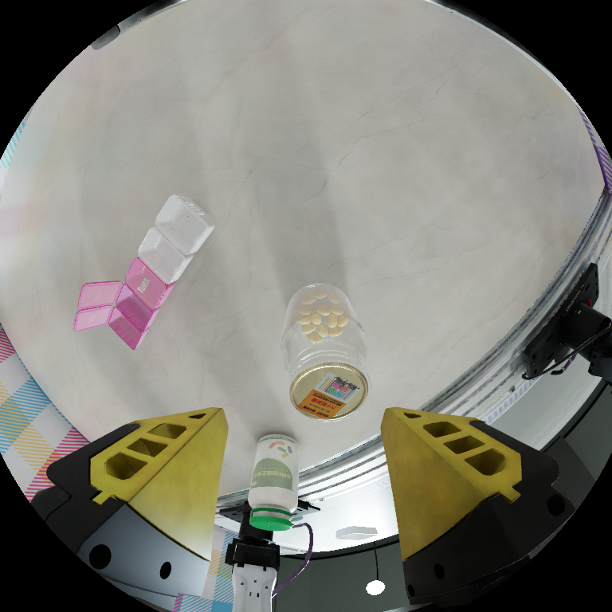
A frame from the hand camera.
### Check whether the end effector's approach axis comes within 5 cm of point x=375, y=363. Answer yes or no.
No

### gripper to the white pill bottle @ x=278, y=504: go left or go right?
left

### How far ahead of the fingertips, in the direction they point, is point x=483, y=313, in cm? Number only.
10.4

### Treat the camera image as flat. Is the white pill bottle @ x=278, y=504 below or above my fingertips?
Below

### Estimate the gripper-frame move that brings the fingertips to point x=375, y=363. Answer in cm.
right: 6.6 / down: 4.4 / forward: 10.7

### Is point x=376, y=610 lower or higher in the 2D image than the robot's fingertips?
Lower

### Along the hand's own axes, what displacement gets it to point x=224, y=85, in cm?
left: 6.2 / up: 19.8 / forward: 10.0

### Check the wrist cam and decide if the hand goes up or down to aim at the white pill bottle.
down

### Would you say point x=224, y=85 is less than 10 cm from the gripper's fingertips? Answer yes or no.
No

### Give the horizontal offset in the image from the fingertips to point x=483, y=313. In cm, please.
right: 17.8

